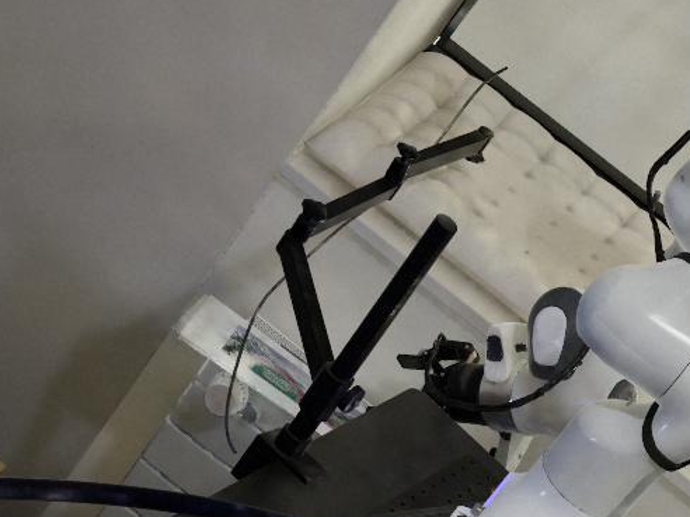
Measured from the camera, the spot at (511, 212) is 4.1 metres away.
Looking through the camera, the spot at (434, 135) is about 4.2 metres away.
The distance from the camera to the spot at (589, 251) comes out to 4.2 metres.
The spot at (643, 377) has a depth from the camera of 3.3 metres.
